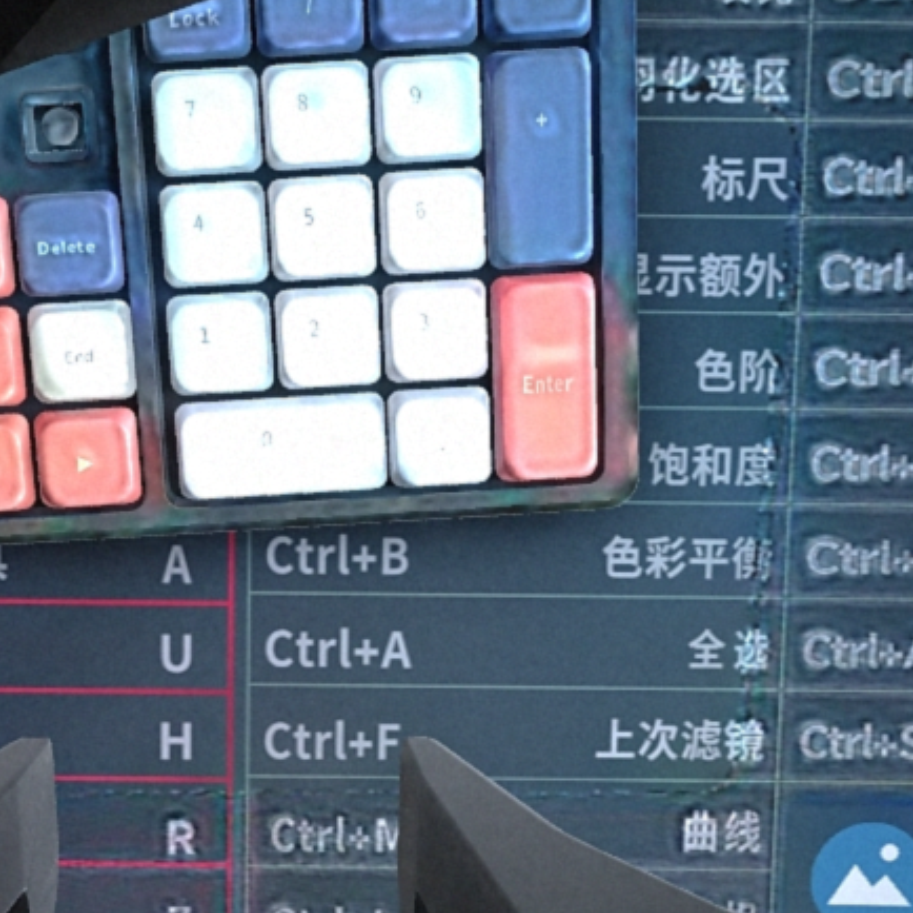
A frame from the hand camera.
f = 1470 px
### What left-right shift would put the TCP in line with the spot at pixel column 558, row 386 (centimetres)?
right by 5.3 centimetres

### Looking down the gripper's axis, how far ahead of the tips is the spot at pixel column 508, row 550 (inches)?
about 5.6 inches

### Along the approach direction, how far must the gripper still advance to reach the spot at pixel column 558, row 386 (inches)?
about 5.1 inches

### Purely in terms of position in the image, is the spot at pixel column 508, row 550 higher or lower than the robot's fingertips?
higher

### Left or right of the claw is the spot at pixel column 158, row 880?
left

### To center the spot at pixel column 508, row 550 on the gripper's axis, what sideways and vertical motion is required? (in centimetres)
right by 4.8 centimetres, down by 4.1 centimetres

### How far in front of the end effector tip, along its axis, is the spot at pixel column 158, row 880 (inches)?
about 4.9 inches

